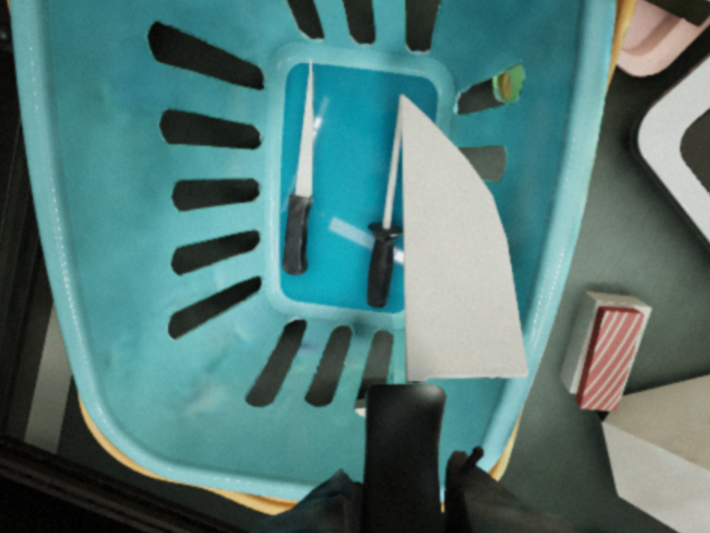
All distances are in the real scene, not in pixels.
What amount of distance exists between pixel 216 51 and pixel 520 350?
256 millimetres

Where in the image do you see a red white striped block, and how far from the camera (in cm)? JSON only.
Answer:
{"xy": [626, 326], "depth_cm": 21.9}

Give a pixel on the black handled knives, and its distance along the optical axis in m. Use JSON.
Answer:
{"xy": [452, 227], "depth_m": 0.088}

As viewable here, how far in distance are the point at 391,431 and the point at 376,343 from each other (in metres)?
0.223

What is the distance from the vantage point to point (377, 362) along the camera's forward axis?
28.8cm

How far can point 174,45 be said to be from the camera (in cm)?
25.0

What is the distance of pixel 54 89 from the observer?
0.137 m

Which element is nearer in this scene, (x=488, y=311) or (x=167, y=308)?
(x=488, y=311)

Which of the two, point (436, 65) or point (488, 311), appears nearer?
point (488, 311)

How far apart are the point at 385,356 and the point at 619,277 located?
176 mm

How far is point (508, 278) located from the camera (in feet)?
0.260

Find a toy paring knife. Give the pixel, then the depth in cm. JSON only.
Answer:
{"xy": [297, 201], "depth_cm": 24.9}

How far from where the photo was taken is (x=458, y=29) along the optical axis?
0.615ft

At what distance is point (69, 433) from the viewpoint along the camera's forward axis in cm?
35.2

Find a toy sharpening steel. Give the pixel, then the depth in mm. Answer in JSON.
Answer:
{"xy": [377, 283], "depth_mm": 250}

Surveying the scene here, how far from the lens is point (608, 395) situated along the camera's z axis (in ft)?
0.765

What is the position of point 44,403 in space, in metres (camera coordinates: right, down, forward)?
(-0.260, 0.117, 0.347)

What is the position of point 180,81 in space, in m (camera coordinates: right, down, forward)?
(-0.078, -0.084, 0.186)

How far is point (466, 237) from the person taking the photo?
0.086 meters

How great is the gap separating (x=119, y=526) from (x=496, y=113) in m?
0.447

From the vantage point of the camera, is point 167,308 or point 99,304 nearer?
point 99,304
